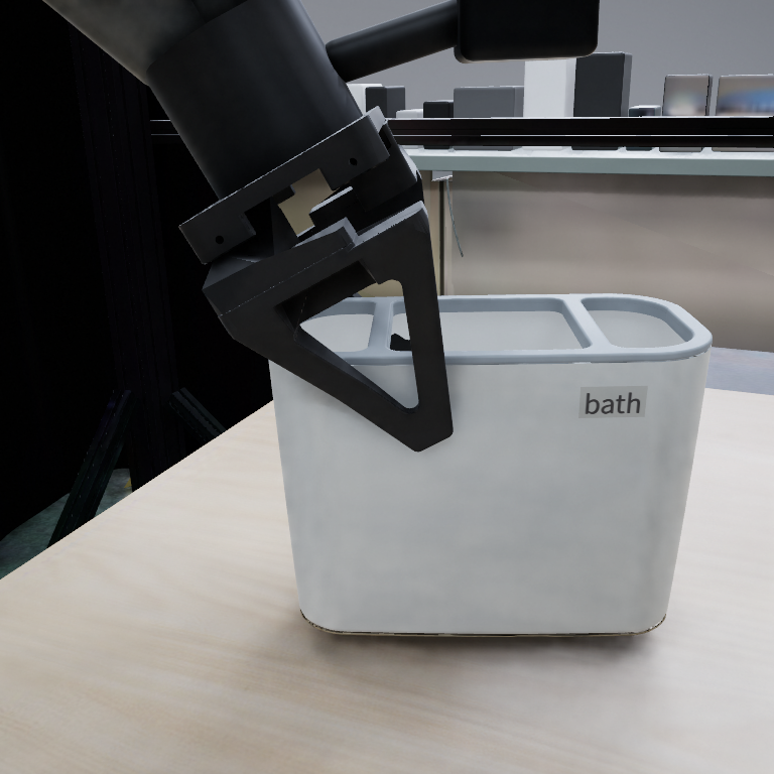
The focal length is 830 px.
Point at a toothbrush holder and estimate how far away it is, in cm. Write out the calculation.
Location: (530, 549)
Opposite edges: (281, 465), (692, 465)
Size in pixels = 692 - 281 = 411 px
True size: about 14.1 cm
Distance from the camera = focal length * true size / size in pixels = 830 * 14.1 / 411 = 28.5 cm
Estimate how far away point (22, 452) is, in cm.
157.4
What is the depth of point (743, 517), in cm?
41.5
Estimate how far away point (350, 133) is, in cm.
23.1
